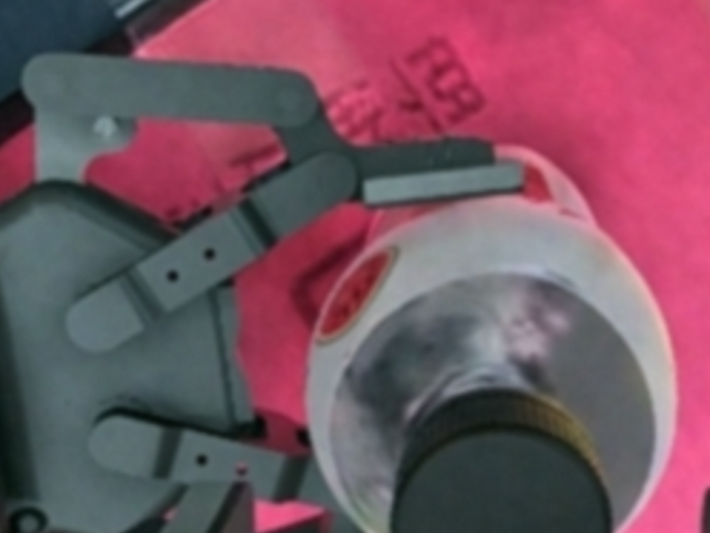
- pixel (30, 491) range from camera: 0.27 meters.
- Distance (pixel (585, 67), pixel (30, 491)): 0.19 meters.
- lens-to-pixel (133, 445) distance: 0.27 meters.
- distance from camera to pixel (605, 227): 0.36 meters.
